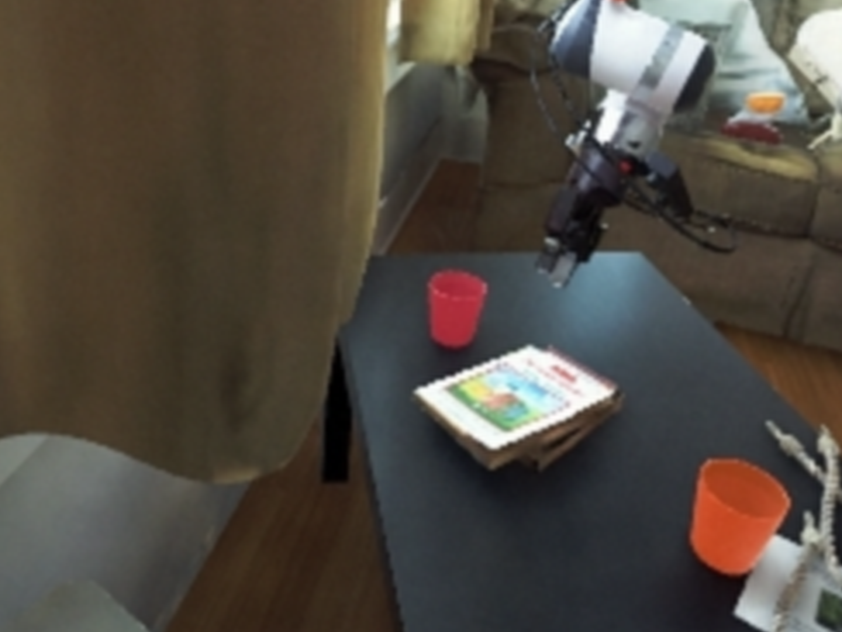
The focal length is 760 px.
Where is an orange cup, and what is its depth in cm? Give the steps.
Pixel: (719, 523)
Edges: (707, 562), (755, 466)
Span in pixels = sqrt((755 - 707)^2 + (562 - 466)^2) = 107 px
True span ≈ 10.3 cm
Depth = focal length * true span / span in pixels = 760 * 10.3 / 107 = 73.2 cm
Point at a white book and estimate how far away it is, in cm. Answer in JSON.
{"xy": [515, 395], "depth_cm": 89.6}
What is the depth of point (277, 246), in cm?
38.6
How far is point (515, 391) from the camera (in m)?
0.903
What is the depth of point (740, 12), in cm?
207.7
